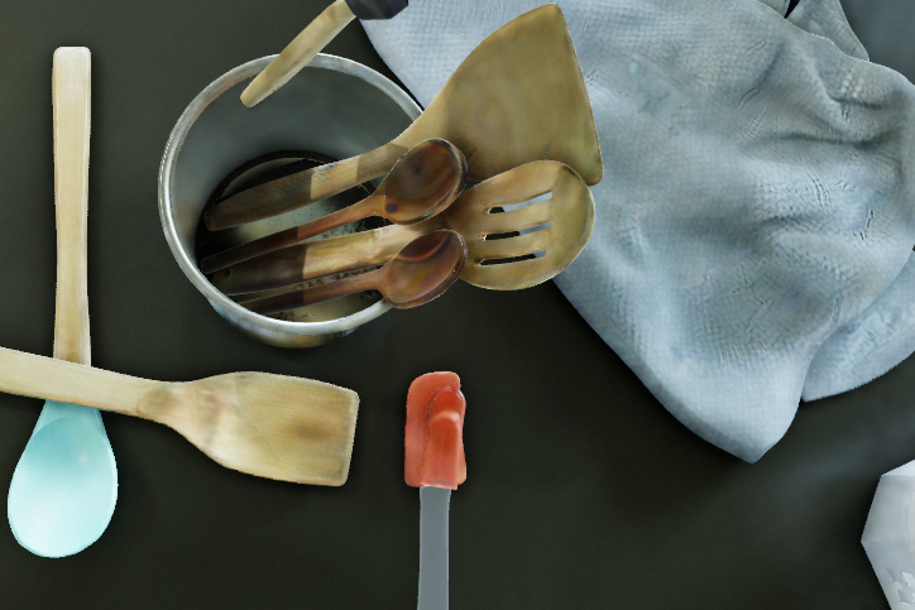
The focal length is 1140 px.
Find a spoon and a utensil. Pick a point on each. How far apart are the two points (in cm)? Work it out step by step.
Spoon: at (66, 454), depth: about 66.2 cm
Utensil: at (429, 466), depth: about 69.8 cm
Gap in the image plane: about 20.8 cm
Depth gap = 69.8 - 66.2 = 3.6 cm
Total distance = sqrt(gap in the image plane^2 + depth gap^2) = sqrt(20.8^2 + 3.6^2) = 21.1 cm
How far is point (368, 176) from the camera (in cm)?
60.8
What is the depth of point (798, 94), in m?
0.788
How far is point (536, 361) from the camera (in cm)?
73.7
